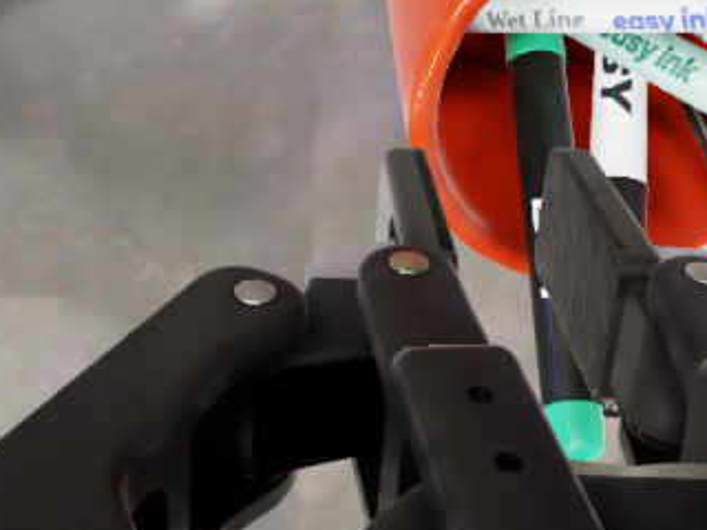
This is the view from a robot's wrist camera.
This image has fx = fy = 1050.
Is the point at (657, 495) in front of the point at (241, 93), as seen from the camera? Write 1 for yes and 0 for no. Answer: 1
What's the camera depth reading for the point at (47, 69) in centimeters? Roughly is fine. Spell it out. Answer: twenty-eight centimetres
In terms of distance from the camera, by what margin does the point at (542, 338) exceed the point at (169, 462) in centimeters? Roughly is fine. Spell it out. Answer: twelve centimetres
From the camera, how far is the point at (120, 398) in centimeters? Roughly is fine. Spell it out. Answer: ten centimetres
Let me know the depth of the point at (308, 270). Use centimeters. Roughly is fine. Spell it out. Answer: fourteen centimetres
How far from the point at (241, 93) is the point at (169, 462) in centimeters? Roughly is fine. Spell it out. Answer: twenty centimetres
